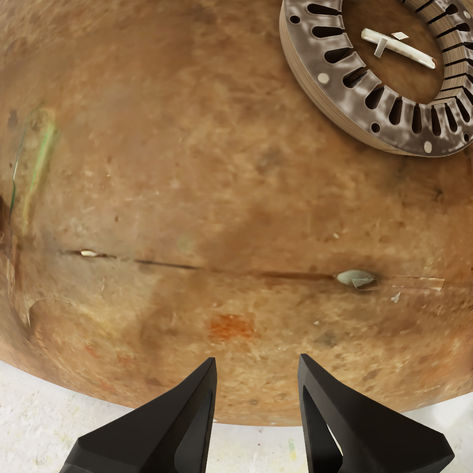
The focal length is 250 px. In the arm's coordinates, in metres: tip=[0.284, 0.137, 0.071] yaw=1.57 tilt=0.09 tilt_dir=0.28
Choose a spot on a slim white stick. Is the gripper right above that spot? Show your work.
Slim white stick: pixel (370, 33)
Where the gripper would land: (254, 299)
Gap right in the picture ≈ 0.065 m
Gap up in the picture ≈ 0.167 m
Picture right, in the arm's axes = (cos(yaw), sin(yaw)) = (cos(1.57), sin(1.57)) = (0.001, 1.000)
Picture up, in the arm's axes = (-sin(yaw), cos(yaw)) = (-1.000, 0.001)
Move = gap right × picture right + gap up × picture up = 0.065 × (0.001, 1.000) + 0.167 × (-1.000, 0.001) = (-0.167, 0.065) m
Target = tip + move = (0.284, 0.137) + (-0.167, 0.065) = (0.117, 0.202) m
Length of the move = √((-0.167)² + 0.065²) = 0.179 m
Lined up (within 0.02 m)? 0.179 ≥ 0.02, so no
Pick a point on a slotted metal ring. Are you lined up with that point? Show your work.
Slotted metal ring: pixel (388, 117)
Where the gripper would land: (254, 299)
Gap right in the picture ≈ 0.064 m
Gap up in the picture ≈ 0.112 m
Picture right, in the arm's axes = (cos(yaw), sin(yaw)) = (cos(1.57), sin(1.57)) = (0.001, 1.000)
Picture up, in the arm's axes = (-sin(yaw), cos(yaw)) = (-1.000, 0.001)
Move = gap right × picture right + gap up × picture up = 0.064 × (0.001, 1.000) + 0.112 × (-1.000, 0.001) = (-0.112, 0.064) m
Target = tip + move = (0.284, 0.137) + (-0.112, 0.064) = (0.172, 0.201) m
Length of the move = √((-0.112)² + 0.064²) = 0.129 m
Lined up (within 0.02 m)? 0.129 ≥ 0.02, so no
